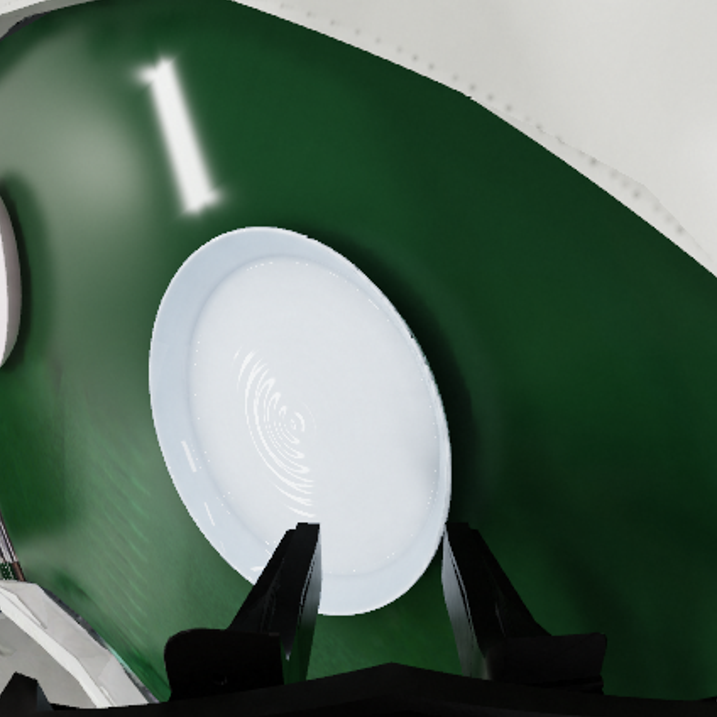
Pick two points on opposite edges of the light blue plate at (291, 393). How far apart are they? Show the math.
Real span ≈ 17.9 cm
Opposite edges: (209, 240), (390, 601)
Span in the image = sqrt((390 - 209)^2 + (601 - 240)^2) = 404 px
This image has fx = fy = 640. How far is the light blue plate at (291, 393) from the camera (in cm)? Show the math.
Distance from the camera = focal length * real span / span in the image = 640 * 17.9 / 404 = 28.4 cm
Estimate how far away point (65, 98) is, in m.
0.38
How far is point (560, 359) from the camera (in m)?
0.21
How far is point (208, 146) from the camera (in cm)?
30.0
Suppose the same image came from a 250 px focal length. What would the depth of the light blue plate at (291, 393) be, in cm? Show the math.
Distance from the camera = focal length * real span / span in the image = 250 * 17.9 / 404 = 11.1 cm
